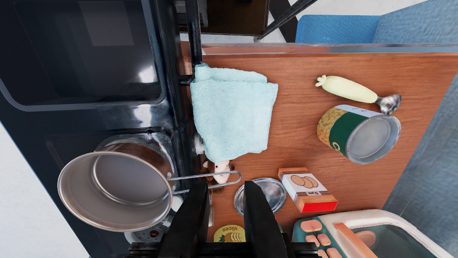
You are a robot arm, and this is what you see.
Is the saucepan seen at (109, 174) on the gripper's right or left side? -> left
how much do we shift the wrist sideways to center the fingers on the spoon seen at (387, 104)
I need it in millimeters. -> 228 right
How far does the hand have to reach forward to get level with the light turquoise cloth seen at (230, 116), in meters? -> 0.086
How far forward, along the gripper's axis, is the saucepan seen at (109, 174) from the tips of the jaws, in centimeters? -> 4.0
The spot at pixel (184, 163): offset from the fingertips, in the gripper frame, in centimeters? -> 5.2 left / 1.3 down / 5.7 forward
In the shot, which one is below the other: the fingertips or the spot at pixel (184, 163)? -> the fingertips
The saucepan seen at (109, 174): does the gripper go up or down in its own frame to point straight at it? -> down
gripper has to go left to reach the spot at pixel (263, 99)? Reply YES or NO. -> NO
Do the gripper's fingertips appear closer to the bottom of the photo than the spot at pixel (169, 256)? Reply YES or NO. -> NO
